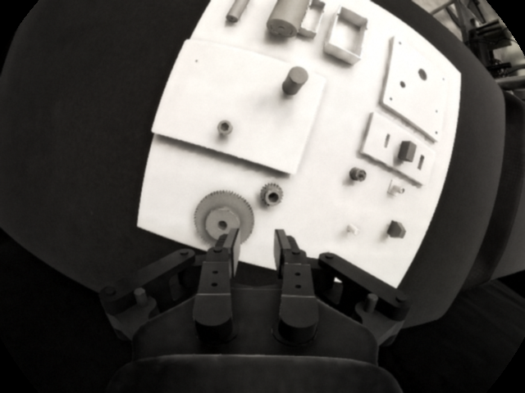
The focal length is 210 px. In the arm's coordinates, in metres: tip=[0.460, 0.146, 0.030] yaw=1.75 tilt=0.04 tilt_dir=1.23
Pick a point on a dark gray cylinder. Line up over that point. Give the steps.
Dark gray cylinder: at (297, 74)
Going straight down, the gripper lands at: (255, 215)
Offset right in the picture ~ 0.029 m
Offset up in the picture ~ 0.132 m
Picture right, in the arm's axes = (cos(yaw), sin(yaw)) = (cos(1.75), sin(1.75)) = (-0.178, 0.984)
Picture up, in the arm's axes = (-sin(yaw), cos(yaw)) = (-0.984, -0.178)
Move = offset right * picture right + offset up * picture up = 0.029 * (-0.178, 0.984) + 0.132 * (-0.984, -0.178) = (-0.135, 0.005) m
Target = tip + move = (0.460, 0.146) + (-0.135, 0.005) = (0.325, 0.151) m
Distance to move = sqrt((-0.135)**2 + 0.005**2) = 0.135 m
Lined up already (within 0.02 m)? 0.135 >= 0.02, so no
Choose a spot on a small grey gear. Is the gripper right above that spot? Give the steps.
Small grey gear: at (267, 191)
Going straight down, the gripper lands at: (255, 215)
Offset right in the picture ~ 0.012 m
Offset up in the picture ~ 0.030 m
Picture right, in the arm's axes = (cos(yaw), sin(yaw)) = (cos(1.75), sin(1.75)) = (-0.178, 0.984)
Picture up, in the arm's axes = (-sin(yaw), cos(yaw)) = (-0.984, -0.178)
Move = offset right * picture right + offset up * picture up = 0.012 * (-0.178, 0.984) + 0.030 * (-0.984, -0.178) = (-0.032, 0.006) m
Target = tip + move = (0.460, 0.146) + (-0.032, 0.006) = (0.428, 0.152) m
Distance to move = sqrt((-0.032)**2 + 0.006**2) = 0.033 m
Lined up (within 0.02 m)? 0.033 >= 0.02, so no
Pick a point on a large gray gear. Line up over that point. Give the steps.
Large gray gear: at (218, 206)
Going straight down, the gripper lands at: (255, 215)
Offset right in the picture ~ -0.037 m
Offset up in the picture ~ 0.012 m
Picture right, in the arm's axes = (cos(yaw), sin(yaw)) = (cos(1.75), sin(1.75)) = (-0.178, 0.984)
Picture up, in the arm's axes = (-sin(yaw), cos(yaw)) = (-0.984, -0.178)
Move = offset right * picture right + offset up * picture up = -0.037 * (-0.178, 0.984) + 0.012 * (-0.984, -0.178) = (-0.005, -0.039) m
Target = tip + move = (0.460, 0.146) + (-0.005, -0.039) = (0.455, 0.107) m
Distance to move = sqrt((-0.005)**2 + (-0.039)**2) = 0.039 m
Lined up already (within 0.02 m)? 0.039 >= 0.02, so no
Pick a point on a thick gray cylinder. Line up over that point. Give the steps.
Thick gray cylinder: at (282, 12)
Going straight down, the gripper lands at: (255, 215)
Offset right in the picture ~ 0.020 m
Offset up in the picture ~ 0.209 m
Picture right, in the arm's axes = (cos(yaw), sin(yaw)) = (cos(1.75), sin(1.75)) = (-0.178, 0.984)
Picture up, in the arm's axes = (-sin(yaw), cos(yaw)) = (-0.984, -0.178)
Move = offset right * picture right + offset up * picture up = 0.020 * (-0.178, 0.984) + 0.209 * (-0.984, -0.178) = (-0.209, -0.018) m
Target = tip + move = (0.460, 0.146) + (-0.209, -0.018) = (0.251, 0.128) m
Distance to move = sqrt((-0.209)**2 + (-0.018)**2) = 0.210 m
Lined up already (within 0.02 m)? 0.210 >= 0.02, so no
